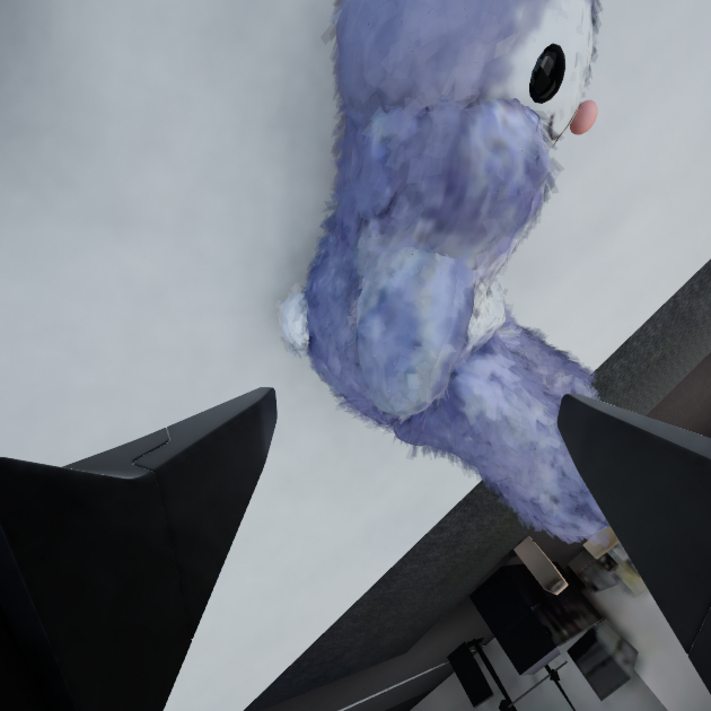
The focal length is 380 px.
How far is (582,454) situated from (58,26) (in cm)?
21.8

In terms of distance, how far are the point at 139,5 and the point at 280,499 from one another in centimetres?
33.3

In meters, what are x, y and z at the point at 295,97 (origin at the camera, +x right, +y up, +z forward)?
(-0.028, 0.120, 0.177)

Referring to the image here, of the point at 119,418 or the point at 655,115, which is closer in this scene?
the point at 119,418

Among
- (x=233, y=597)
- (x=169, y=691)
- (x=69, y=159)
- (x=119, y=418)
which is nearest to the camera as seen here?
(x=169, y=691)

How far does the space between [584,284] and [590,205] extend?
86mm

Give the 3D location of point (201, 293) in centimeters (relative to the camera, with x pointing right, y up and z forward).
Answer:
(-8.4, 3.4, 21.1)

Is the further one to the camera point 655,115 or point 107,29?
point 655,115

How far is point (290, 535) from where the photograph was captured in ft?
1.284

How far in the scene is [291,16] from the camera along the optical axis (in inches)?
6.32

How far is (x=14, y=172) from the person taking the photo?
153 mm

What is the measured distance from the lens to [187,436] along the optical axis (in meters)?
0.071

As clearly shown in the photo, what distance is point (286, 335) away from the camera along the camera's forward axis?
8.29 inches

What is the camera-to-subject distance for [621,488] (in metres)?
0.081

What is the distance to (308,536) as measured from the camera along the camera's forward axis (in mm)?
408

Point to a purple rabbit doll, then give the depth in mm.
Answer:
(406, 328), 129 mm

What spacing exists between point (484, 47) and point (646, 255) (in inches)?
15.09

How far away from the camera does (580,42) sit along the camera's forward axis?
0.395ft
